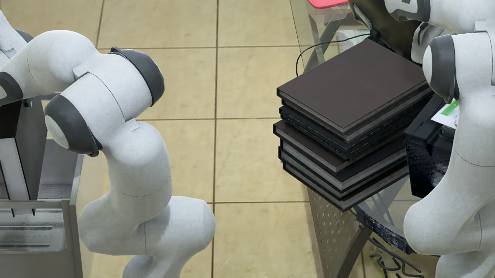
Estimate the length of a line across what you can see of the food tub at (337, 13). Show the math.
Actual size ≈ 11.4 cm
Edges: (307, 11), (346, 14)
Size in the image = √((346 − 307)² + (14 − 11)²) = 39 px
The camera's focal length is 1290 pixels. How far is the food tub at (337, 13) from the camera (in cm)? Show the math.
Depth = focal length × actual size ÷ size in the image = 1290 × 11.4 ÷ 39 = 377.1 cm
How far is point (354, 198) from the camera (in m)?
2.991
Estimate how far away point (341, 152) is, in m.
2.879
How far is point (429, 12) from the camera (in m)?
2.432
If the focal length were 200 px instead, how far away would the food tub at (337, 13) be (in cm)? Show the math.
Depth = focal length × actual size ÷ size in the image = 200 × 11.4 ÷ 39 = 58.5 cm
